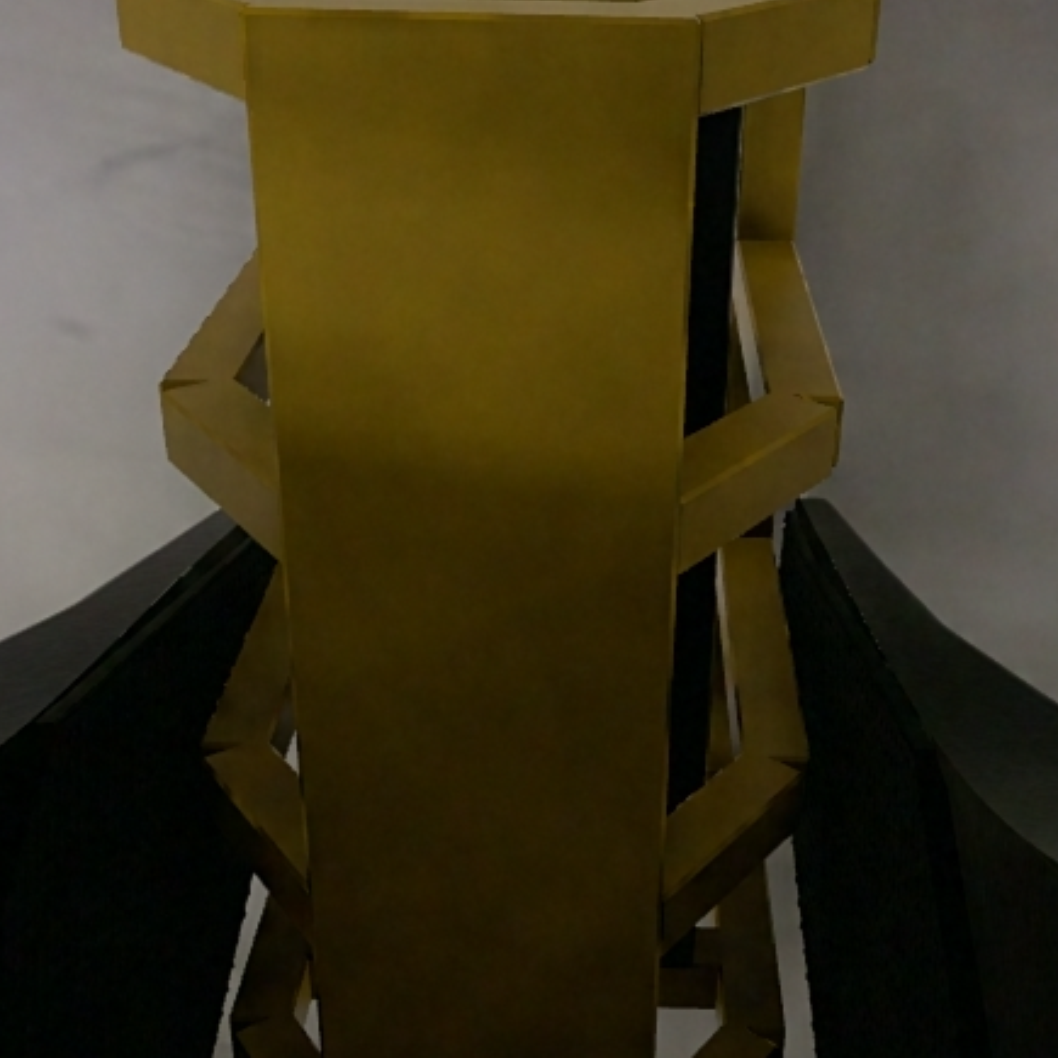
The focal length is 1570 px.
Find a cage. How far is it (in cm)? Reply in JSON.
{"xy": [560, 363], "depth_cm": 8.2}
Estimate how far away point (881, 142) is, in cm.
16.0
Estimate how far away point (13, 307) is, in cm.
16.8
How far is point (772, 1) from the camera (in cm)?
8.0
